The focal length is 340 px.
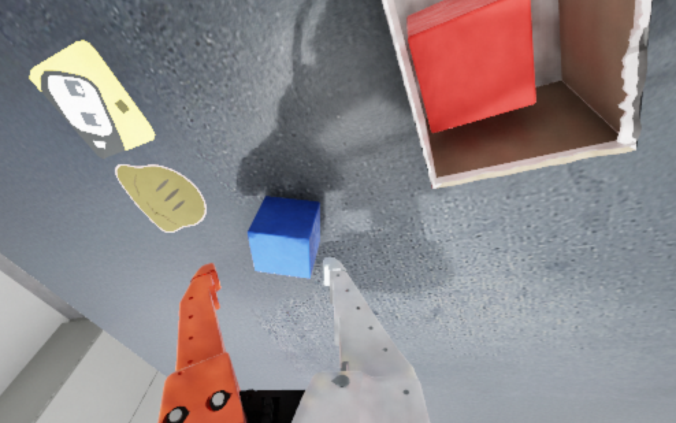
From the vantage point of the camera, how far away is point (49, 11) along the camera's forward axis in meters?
0.132

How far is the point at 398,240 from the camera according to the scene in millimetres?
185

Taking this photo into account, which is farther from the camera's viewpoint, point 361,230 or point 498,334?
point 498,334

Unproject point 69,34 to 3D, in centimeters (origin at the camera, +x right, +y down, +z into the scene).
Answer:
(-11.3, -7.4, 13.7)

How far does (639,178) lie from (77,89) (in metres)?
0.249

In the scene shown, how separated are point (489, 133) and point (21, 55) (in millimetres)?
199

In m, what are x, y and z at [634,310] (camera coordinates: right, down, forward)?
(0.164, 0.055, 0.194)

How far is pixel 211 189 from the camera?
0.181 m

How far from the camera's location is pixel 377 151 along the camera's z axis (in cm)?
15.3

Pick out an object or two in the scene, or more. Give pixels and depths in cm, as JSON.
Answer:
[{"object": "red cube", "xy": [467, 59], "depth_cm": 9.5}, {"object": "blue cube", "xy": [285, 238], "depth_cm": 15.5}]

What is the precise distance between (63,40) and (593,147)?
0.197 meters

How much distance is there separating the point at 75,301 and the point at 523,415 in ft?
1.327

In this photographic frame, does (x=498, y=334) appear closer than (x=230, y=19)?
No

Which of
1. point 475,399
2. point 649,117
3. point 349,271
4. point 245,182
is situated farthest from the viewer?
point 475,399

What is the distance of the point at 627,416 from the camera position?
27.1 centimetres

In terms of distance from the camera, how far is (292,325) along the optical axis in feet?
0.845

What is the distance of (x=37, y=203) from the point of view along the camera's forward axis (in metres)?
0.209

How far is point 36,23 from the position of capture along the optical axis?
0.136 metres
